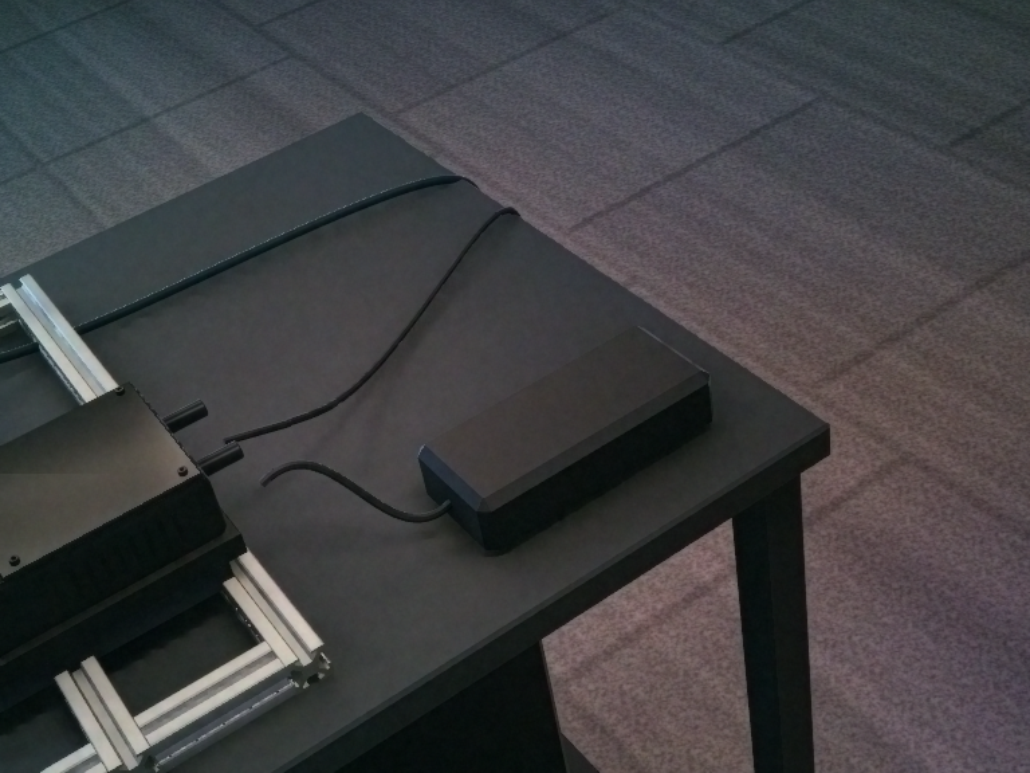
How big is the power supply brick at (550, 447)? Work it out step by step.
True size ≈ 14.0 cm
Endpoints: (451, 503), (696, 365)
Size in the image = √((696 - 451)² + (503 - 365)²) = 281 px
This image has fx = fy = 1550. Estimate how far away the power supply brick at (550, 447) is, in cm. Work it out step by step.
Distance = focal length · true size / size in the image = 1550 · 14.0 / 281 = 77.2 cm
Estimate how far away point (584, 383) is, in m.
0.77
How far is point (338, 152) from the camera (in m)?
1.05
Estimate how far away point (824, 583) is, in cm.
164.1
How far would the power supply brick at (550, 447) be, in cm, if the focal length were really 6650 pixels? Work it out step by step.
Distance = focal length · true size / size in the image = 6650 · 14.0 / 281 = 331.3 cm
